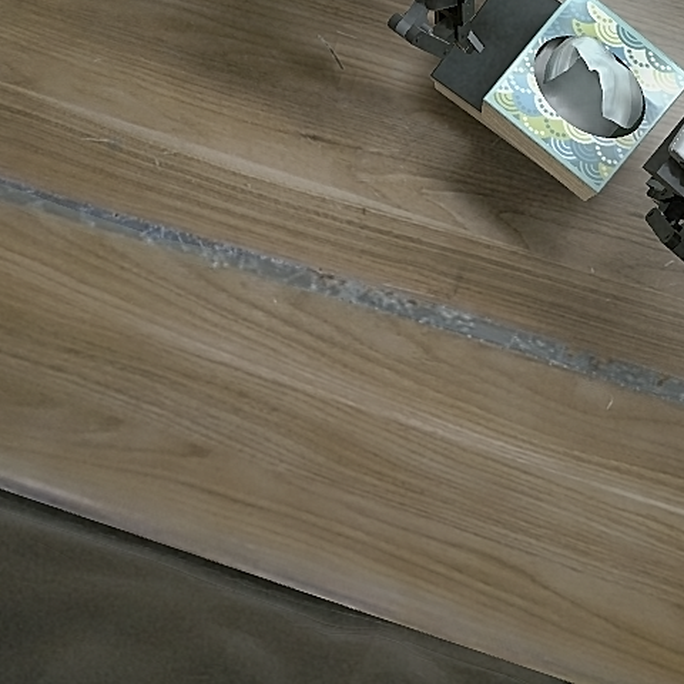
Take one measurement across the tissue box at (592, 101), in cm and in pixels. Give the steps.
True size ≈ 11.0 cm
Edges: (526, 47), (641, 141)
Size in pixels = √((641 - 526)² + (141 - 47)²) = 149 px
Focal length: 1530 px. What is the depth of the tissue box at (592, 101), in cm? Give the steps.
Distance = focal length · true size / size in pixels = 1530 · 11.0 / 149 = 113.0 cm
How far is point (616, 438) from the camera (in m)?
1.327
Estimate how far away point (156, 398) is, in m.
1.360
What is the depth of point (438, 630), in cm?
133.2
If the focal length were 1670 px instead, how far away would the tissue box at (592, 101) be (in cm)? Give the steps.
Distance = focal length · true size / size in pixels = 1670 · 11.0 / 149 = 123.3 cm
